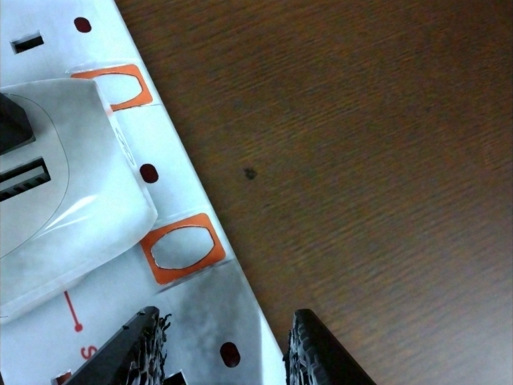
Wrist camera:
Q: please estimate depth for pixel (407, 43)
A: 16.3cm
Q: please estimate depth for pixel (98, 119)
A: 9.2cm
Q: please estimate depth for pixel (87, 327)
A: 10.8cm
Q: Determine whether the gripper is lined up with pixel (407, 43) to a tolerance of 4cm.
A: no
Q: Determine whether the gripper is lined up with pixel (87, 327) to a tolerance of 2.6cm.
A: no
Q: L/R offset to pixel (98, 119) from the tips?
A: left: 2.7cm
Q: Vertically, in the tool's frame, how far is it from the tool tip's line to pixel (98, 119)?
A: up: 4.5cm
